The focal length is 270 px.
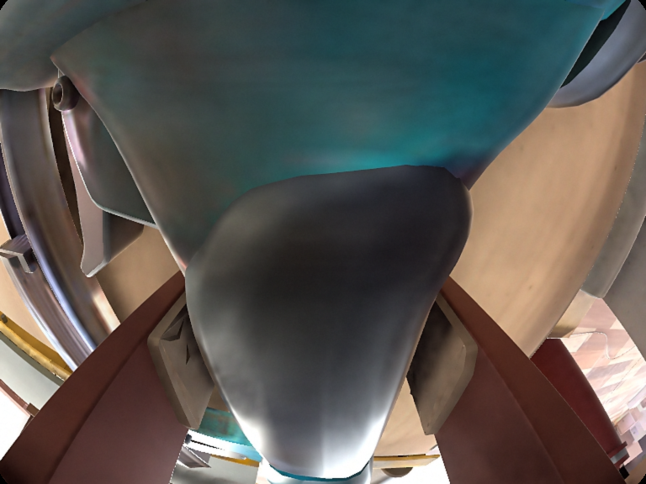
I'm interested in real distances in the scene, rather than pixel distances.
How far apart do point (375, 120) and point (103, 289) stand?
11.1cm

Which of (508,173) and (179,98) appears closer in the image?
(179,98)

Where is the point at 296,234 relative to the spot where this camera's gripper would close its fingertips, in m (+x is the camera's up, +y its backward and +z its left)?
(0.012, 0.047, 0.000)

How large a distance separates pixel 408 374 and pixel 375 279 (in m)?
0.038

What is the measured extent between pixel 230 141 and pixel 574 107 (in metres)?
0.091

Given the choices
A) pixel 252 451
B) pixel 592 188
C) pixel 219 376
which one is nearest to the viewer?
pixel 219 376

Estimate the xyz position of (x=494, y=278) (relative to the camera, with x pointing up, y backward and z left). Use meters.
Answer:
(-0.012, -0.075, -0.054)

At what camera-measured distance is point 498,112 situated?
0.019 m

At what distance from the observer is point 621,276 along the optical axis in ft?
0.345

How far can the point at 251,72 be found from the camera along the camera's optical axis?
0.021 m

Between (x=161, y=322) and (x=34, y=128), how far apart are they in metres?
0.070

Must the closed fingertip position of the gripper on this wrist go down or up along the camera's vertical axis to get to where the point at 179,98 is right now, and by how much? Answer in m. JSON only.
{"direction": "up", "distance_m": 0.026}

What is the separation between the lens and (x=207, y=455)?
0.136m

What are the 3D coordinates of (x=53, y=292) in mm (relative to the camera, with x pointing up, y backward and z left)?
(-16, -54, 83)

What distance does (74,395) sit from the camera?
0.018 meters

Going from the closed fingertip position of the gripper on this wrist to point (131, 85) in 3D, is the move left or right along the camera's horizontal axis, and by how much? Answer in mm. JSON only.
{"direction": "left", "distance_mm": 20}

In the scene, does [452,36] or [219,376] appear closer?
[452,36]

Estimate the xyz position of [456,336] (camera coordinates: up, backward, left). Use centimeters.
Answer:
(-1.3, -3.4, -1.9)

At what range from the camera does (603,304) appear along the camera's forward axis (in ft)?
2.950

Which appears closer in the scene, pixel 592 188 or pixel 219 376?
pixel 219 376

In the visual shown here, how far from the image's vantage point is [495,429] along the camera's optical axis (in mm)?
23

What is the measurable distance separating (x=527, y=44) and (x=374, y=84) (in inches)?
0.56

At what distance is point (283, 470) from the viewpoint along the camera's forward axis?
0.198ft

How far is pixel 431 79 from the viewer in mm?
19

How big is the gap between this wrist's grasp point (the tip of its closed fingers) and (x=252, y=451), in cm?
7.5

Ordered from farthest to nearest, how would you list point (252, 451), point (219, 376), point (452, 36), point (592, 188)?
1. point (252, 451)
2. point (592, 188)
3. point (219, 376)
4. point (452, 36)

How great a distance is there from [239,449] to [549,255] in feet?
0.446
